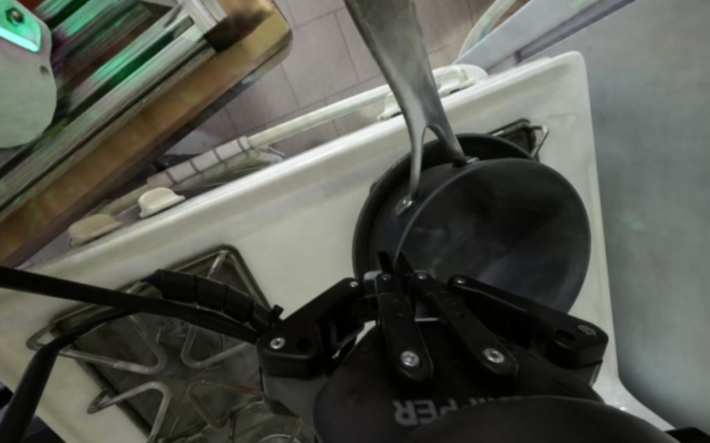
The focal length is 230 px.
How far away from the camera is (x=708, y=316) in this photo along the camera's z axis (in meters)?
0.29

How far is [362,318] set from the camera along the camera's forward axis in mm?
118

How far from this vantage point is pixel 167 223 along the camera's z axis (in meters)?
0.24

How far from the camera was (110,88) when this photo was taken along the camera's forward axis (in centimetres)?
28.5

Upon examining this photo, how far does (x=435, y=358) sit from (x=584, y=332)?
0.06 meters

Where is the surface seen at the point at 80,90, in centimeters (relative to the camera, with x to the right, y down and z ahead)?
(-32.7, -15.6, 27.2)

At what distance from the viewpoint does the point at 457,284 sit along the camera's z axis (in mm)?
117

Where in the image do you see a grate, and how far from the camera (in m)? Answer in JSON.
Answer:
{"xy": [70, 351], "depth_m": 0.233}

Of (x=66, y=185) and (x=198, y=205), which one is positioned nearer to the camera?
(x=198, y=205)

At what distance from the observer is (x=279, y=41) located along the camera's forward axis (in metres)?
0.33

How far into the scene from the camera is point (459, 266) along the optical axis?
26.0 centimetres

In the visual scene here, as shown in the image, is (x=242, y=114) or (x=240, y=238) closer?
(x=240, y=238)

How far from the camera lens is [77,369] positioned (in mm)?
273

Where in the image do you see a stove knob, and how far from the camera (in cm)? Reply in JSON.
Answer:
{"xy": [89, 224], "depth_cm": 29.0}

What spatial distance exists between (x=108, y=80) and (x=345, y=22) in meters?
1.06

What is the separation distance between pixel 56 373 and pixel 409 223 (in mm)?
441

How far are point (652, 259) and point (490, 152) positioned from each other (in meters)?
0.32

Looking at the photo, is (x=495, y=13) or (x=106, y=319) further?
(x=495, y=13)

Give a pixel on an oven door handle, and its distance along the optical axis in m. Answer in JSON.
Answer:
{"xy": [379, 91], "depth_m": 0.382}

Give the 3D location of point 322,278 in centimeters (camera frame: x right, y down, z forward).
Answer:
(-4.2, 7.4, 29.5)
